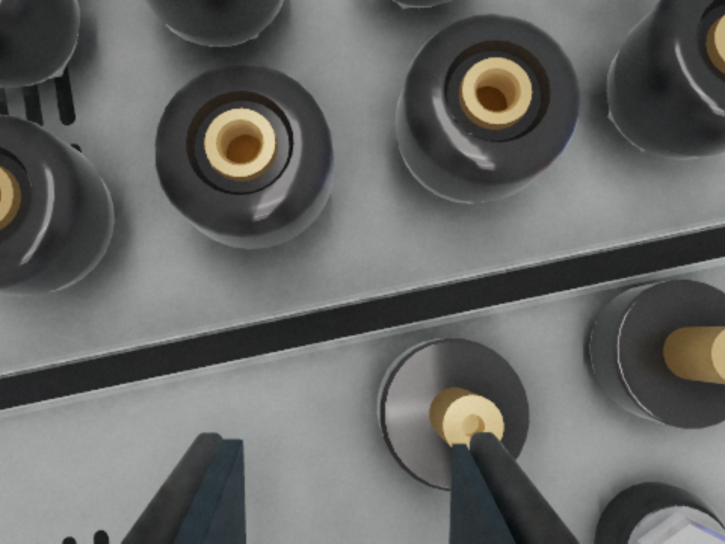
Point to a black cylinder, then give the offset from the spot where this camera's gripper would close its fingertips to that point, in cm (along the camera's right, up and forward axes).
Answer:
(491, 82), offset (2.6, 6.9, 1.8)

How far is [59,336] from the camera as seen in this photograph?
0.120m

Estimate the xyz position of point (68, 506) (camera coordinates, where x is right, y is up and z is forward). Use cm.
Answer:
(-6.9, -5.5, 12.9)

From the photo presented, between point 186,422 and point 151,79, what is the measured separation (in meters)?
0.081

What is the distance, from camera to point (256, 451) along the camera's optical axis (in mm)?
133

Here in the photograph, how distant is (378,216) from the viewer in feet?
0.415

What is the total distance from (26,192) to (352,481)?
0.093 metres

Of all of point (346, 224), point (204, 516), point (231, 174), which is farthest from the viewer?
point (346, 224)

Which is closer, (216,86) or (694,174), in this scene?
(216,86)

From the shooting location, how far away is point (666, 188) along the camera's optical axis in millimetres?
130

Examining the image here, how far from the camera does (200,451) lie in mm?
75

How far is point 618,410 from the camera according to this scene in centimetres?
13.8

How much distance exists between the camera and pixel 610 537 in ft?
0.420

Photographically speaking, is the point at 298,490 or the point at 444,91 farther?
the point at 298,490

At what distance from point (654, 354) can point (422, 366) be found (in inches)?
1.97

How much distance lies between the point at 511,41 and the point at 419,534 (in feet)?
0.353

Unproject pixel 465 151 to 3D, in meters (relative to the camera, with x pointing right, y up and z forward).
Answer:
(0.017, 0.020, 0.096)

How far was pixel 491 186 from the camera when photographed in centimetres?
10.0
